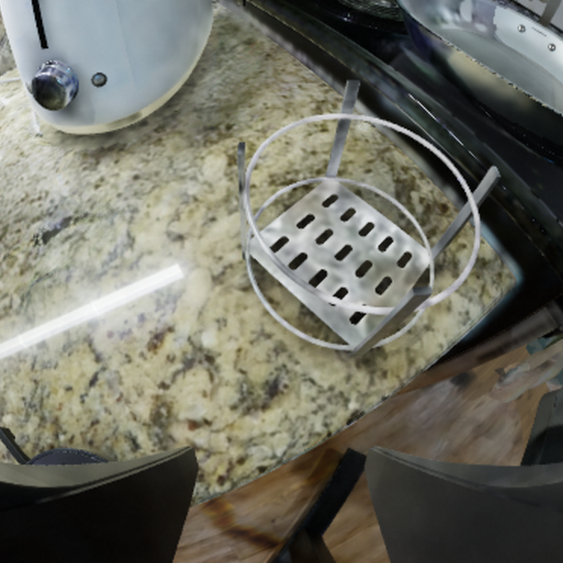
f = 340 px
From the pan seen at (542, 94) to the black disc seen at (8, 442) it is 0.54 m.
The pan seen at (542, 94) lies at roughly 0.25 m from the camera.
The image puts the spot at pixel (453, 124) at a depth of 0.22 m.
